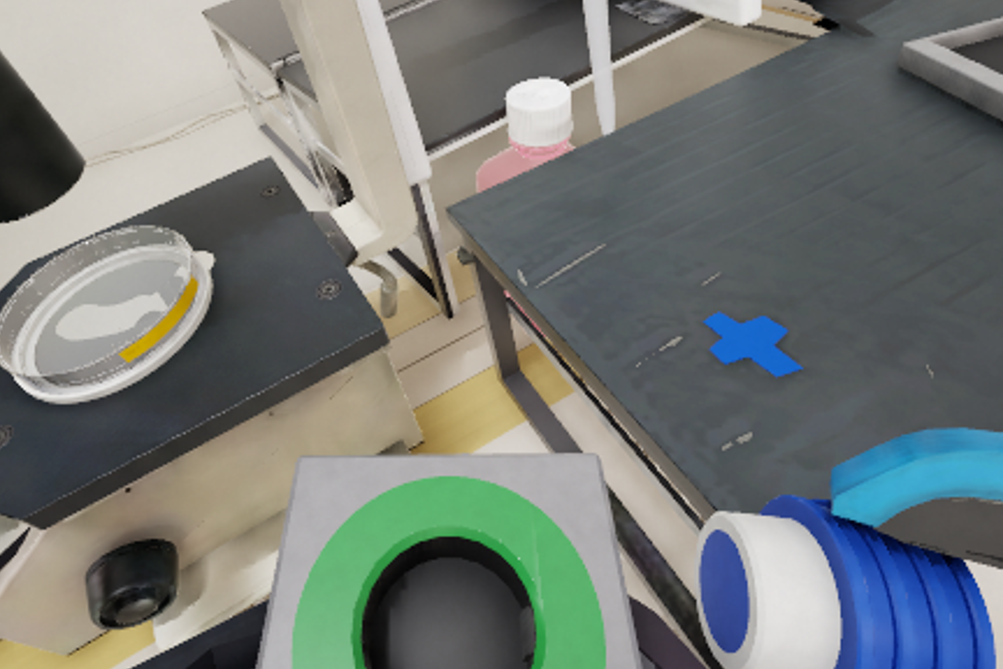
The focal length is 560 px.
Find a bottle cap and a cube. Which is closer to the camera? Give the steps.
Bottle cap: pixel (549, 121), depth ≈ 33.8 cm
Cube: pixel (509, 584), depth ≈ 12.1 cm
Comparison: 12.1 < 33.8
Closer to the camera: cube
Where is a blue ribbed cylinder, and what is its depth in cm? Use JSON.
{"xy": [841, 653], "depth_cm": 10.4}
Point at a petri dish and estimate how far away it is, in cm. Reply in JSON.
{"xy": [49, 340], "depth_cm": 24.7}
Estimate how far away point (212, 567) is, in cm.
35.1
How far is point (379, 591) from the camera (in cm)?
11.7
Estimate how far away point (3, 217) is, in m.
0.207
